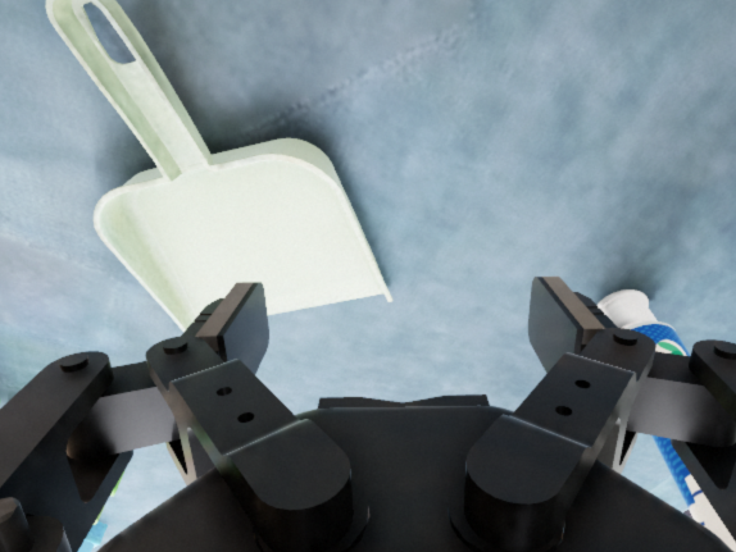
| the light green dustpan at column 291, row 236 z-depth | 0.261 m |
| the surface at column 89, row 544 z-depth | 0.468 m |
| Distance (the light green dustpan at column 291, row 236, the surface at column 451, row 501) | 0.209 m |
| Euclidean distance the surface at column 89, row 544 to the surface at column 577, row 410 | 0.540 m |
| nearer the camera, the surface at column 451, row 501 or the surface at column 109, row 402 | the surface at column 451, row 501 |
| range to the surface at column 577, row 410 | 0.074 m |
